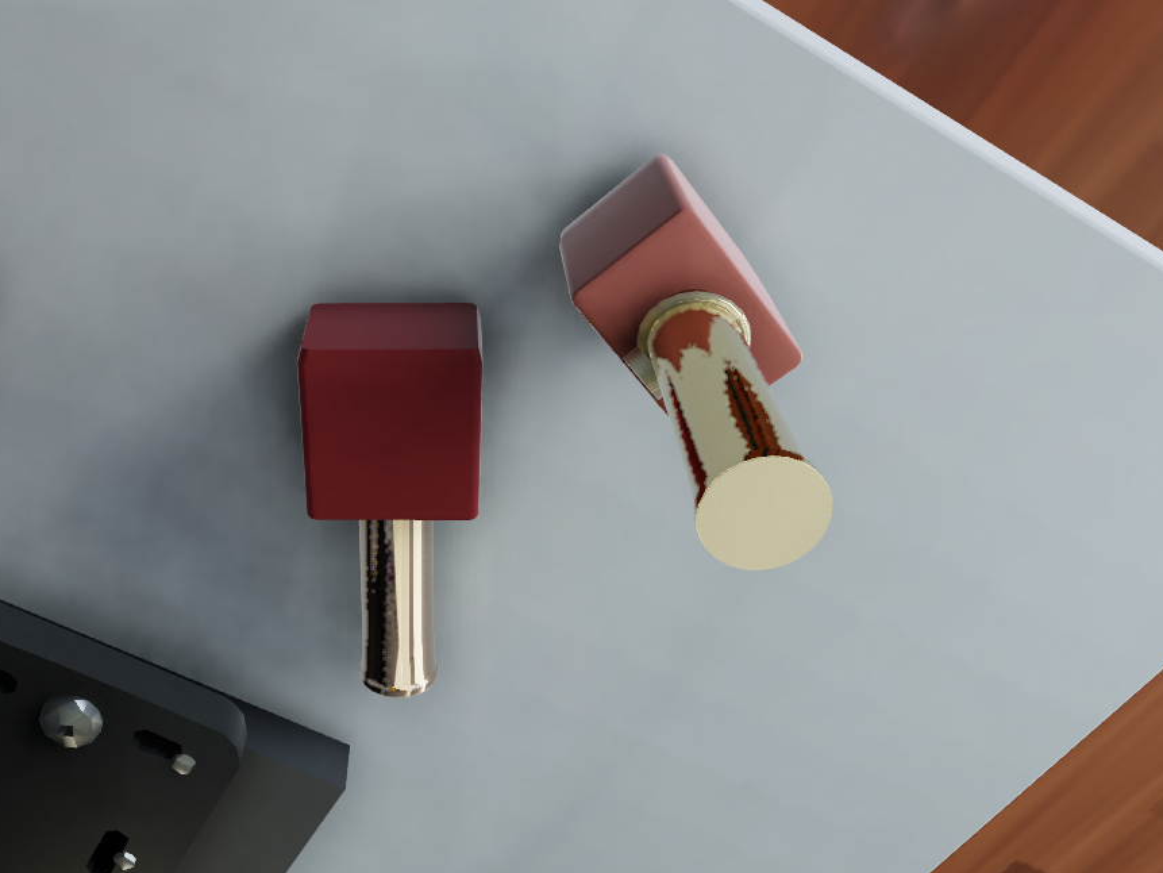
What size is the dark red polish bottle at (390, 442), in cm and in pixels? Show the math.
Real span ≈ 3.8 cm
Opposite edges: (390, 302), (390, 520)
Span in pixels = 520 − 302 = 218 px
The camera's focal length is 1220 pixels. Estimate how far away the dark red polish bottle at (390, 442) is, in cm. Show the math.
Distance = focal length × real span / span in pixels = 1220 × 3.8 / 218 = 21.3 cm
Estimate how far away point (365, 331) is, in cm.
20.4
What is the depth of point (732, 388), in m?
0.15
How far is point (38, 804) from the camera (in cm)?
25.6
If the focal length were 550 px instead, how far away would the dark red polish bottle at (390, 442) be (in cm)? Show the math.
Distance = focal length × real span / span in pixels = 550 × 3.8 / 218 = 9.6 cm
